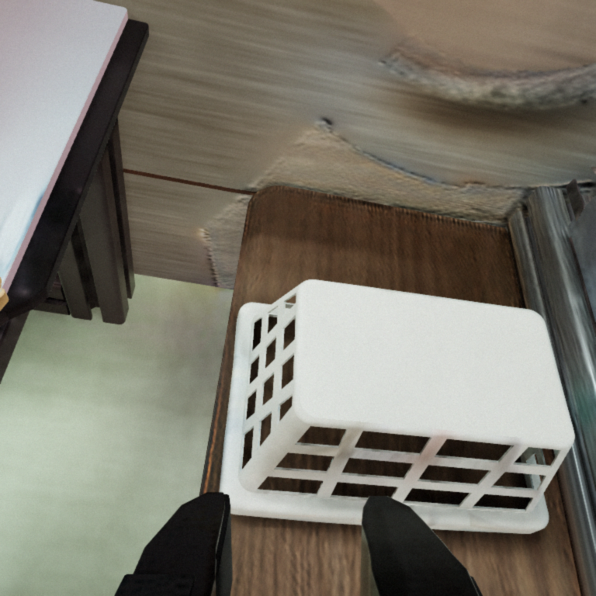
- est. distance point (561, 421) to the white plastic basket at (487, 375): 3 cm
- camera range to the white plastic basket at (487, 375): 21 cm
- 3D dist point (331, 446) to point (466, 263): 18 cm
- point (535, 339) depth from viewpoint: 22 cm
